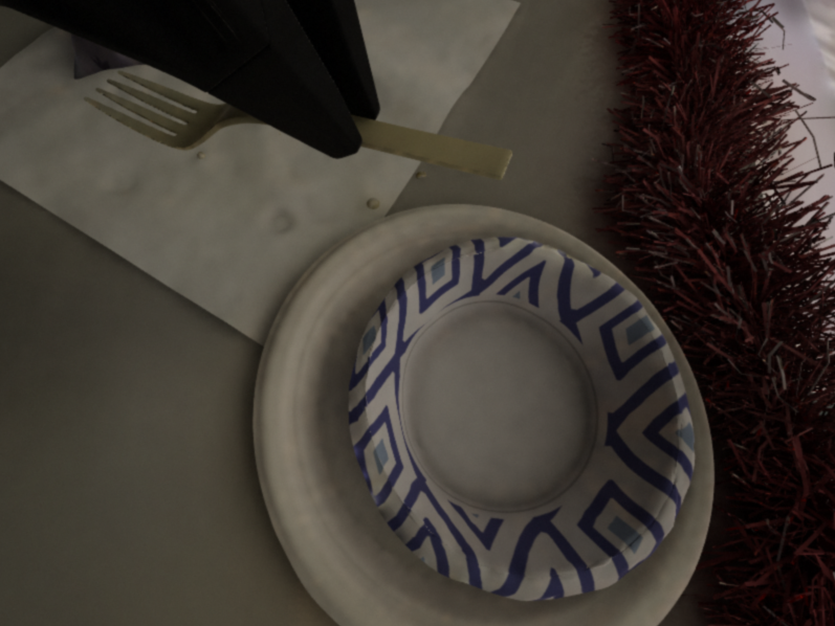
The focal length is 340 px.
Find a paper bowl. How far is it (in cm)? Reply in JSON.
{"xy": [585, 431], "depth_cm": 17.6}
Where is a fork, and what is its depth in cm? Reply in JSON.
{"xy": [210, 124], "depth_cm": 12.5}
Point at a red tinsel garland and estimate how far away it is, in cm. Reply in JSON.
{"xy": [755, 396], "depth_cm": 17.0}
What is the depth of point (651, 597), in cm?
13.9
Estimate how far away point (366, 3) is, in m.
0.280
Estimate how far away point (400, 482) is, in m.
0.137
